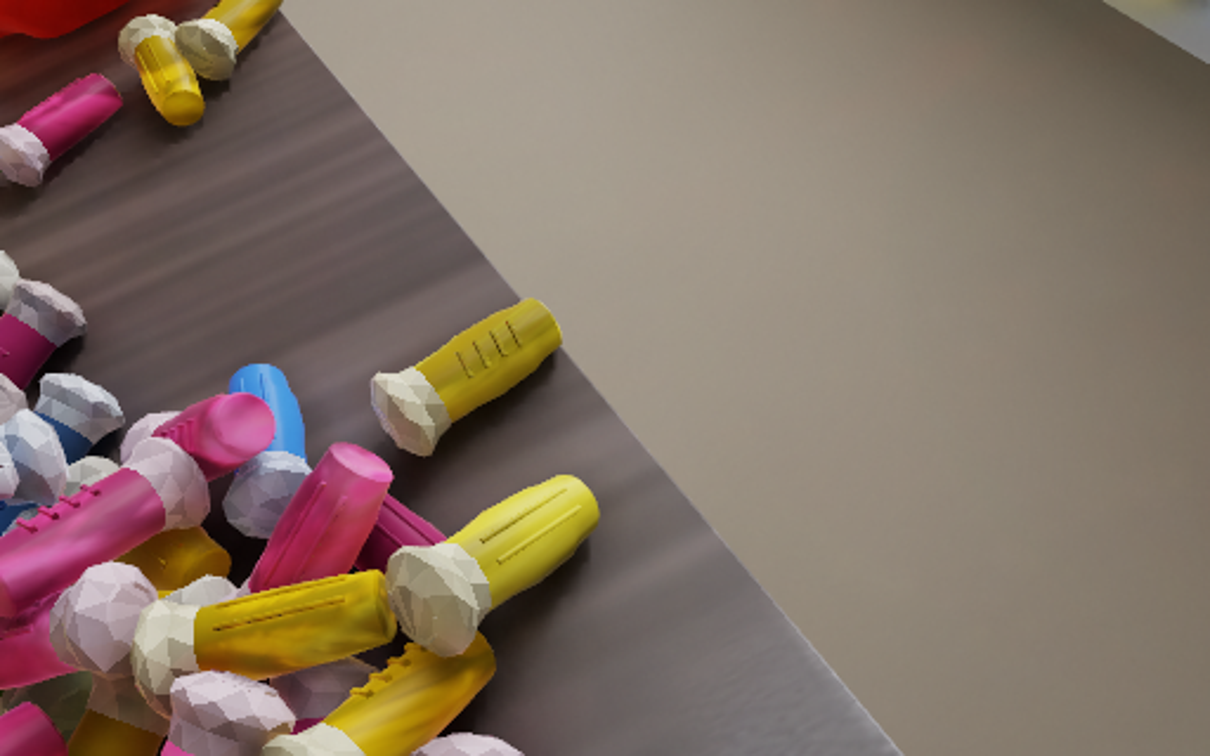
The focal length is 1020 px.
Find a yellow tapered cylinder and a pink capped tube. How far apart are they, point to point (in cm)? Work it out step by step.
Yellow tapered cylinder: at (166, 93), depth ≈ 40.3 cm
Pink capped tube: at (242, 435), depth ≈ 25.6 cm
Difference across the image ≈ 15.2 cm
Depth difference = 40.3 - 25.6 = 14.7 cm
Straight-line distance = √(difference across the image² + depth difference²) = √(15.2² + 14.7²) = 21.1 cm
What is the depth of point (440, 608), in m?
0.21
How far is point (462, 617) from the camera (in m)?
0.21
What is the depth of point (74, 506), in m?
0.24
